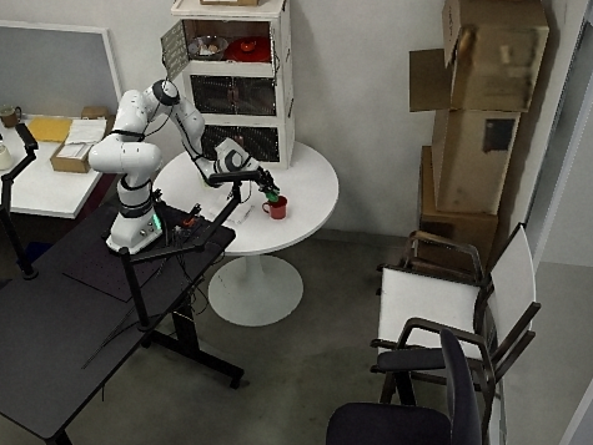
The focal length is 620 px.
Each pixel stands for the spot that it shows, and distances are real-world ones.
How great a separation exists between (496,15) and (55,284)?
6.260 feet

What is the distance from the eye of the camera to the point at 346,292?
11.448 feet

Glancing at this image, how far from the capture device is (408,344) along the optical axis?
2484 mm

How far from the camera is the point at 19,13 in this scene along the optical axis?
10.322 ft

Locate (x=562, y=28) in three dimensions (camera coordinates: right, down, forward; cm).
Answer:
(95.5, -69.9, 223.3)

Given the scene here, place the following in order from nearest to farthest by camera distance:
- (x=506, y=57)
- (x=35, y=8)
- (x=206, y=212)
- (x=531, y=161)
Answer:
1. (x=506, y=57)
2. (x=531, y=161)
3. (x=206, y=212)
4. (x=35, y=8)

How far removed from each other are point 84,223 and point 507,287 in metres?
1.74

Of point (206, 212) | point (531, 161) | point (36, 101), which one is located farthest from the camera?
point (36, 101)

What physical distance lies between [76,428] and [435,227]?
6.292ft

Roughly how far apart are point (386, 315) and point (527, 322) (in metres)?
0.60

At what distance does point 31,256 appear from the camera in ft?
11.81

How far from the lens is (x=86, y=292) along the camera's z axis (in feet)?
7.34

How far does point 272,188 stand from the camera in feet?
9.07

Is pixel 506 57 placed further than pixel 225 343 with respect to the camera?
No

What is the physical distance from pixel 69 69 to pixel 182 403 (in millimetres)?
1825

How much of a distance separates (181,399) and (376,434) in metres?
1.12

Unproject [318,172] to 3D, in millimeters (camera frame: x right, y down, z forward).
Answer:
(112, -249, 3097)

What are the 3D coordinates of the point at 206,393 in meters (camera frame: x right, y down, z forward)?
(-0.439, 0.836, 3.023)

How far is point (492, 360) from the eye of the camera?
7.950ft

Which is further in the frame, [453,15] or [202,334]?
[202,334]

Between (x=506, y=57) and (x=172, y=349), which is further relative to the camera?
(x=172, y=349)

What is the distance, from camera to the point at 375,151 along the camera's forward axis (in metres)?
3.33

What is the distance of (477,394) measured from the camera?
9.772 feet
